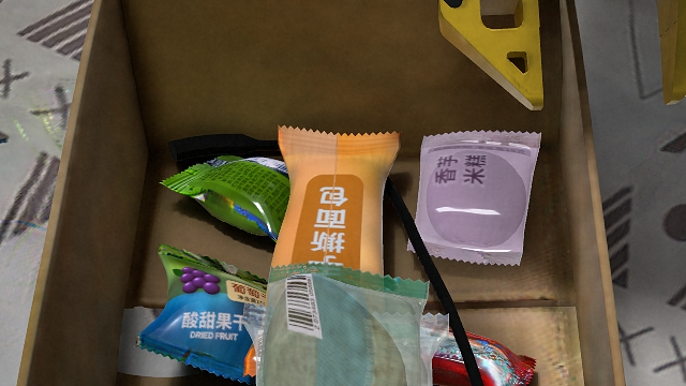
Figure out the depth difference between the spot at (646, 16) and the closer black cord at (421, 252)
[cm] The spot at (646, 16) sits 11.6 centimeters further back.
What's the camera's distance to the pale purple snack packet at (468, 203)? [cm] That's 46.7 centimeters.
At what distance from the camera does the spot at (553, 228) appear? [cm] I'd say 48.2 centimeters.
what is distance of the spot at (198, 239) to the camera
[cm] 48.6 centimeters.
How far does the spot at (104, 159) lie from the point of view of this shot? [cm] 44.1 centimeters, roughly.
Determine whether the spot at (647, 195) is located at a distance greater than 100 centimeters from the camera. no
